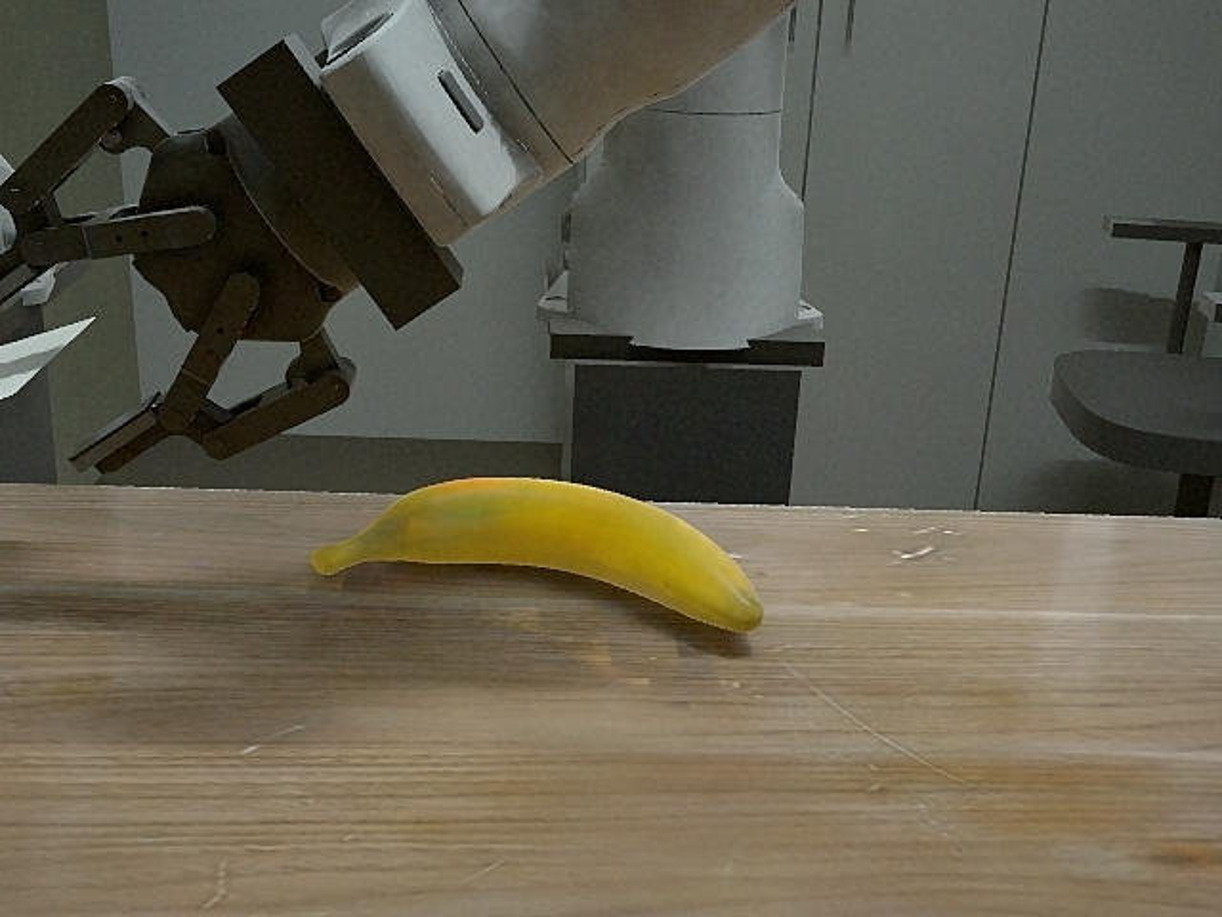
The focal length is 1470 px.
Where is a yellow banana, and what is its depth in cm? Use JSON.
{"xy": [575, 543], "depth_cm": 58.1}
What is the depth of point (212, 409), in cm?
54.9
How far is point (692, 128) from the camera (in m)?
0.869
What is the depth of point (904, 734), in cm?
49.2
